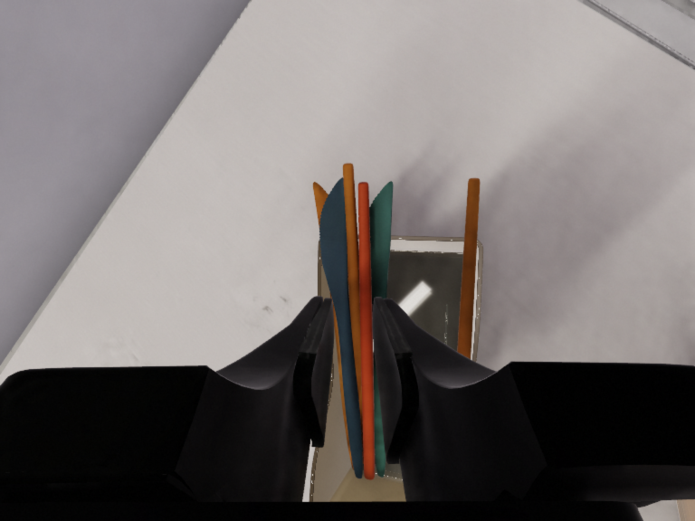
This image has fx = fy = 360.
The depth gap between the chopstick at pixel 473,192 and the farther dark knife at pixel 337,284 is 3.5 centimetres.
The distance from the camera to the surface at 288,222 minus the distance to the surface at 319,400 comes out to 15.3 centimetres.
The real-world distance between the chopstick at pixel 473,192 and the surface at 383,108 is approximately 12.2 centimetres.
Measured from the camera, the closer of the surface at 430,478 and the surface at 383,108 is the surface at 430,478.
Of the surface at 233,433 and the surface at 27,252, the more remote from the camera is the surface at 27,252.
